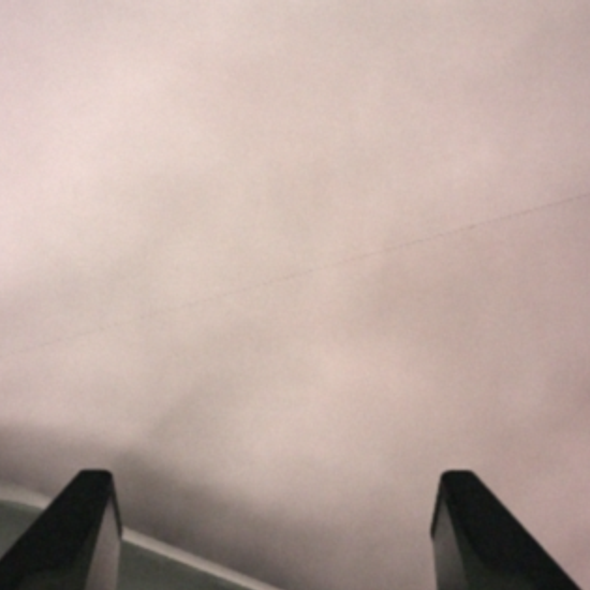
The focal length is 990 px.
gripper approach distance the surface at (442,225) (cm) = 8.2
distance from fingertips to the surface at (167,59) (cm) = 8.5
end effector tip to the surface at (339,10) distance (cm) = 9.2
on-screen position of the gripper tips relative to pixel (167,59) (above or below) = below
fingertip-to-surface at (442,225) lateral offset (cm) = right: 3.1
